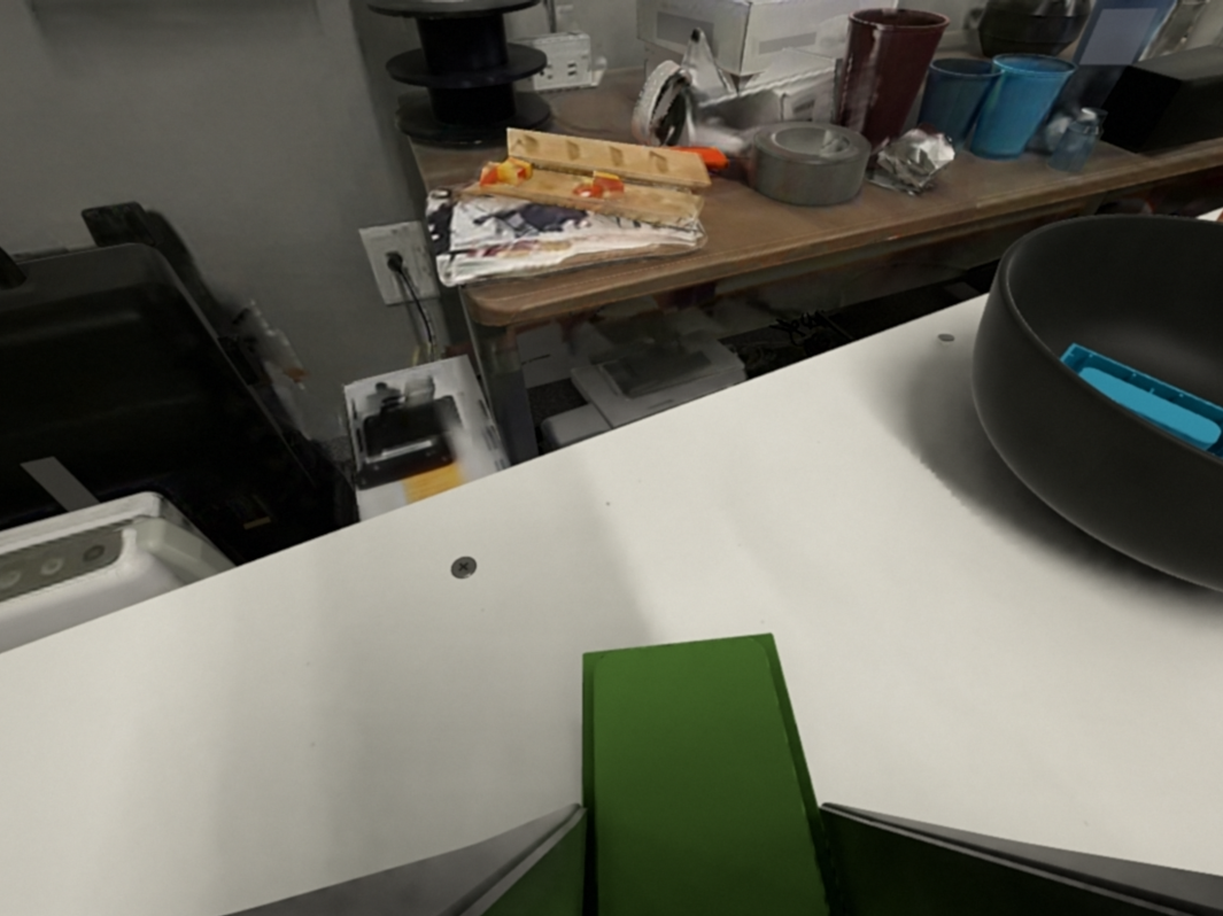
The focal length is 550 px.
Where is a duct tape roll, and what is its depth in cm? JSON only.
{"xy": [825, 148], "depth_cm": 59.2}
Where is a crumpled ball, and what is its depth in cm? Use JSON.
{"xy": [905, 162], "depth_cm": 55.2}
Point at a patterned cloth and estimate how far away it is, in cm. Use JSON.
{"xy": [551, 245], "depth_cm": 46.1}
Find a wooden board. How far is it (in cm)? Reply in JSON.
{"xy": [667, 202], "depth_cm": 49.9}
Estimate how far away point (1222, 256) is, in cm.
22.8
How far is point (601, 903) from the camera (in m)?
0.06
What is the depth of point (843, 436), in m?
0.23
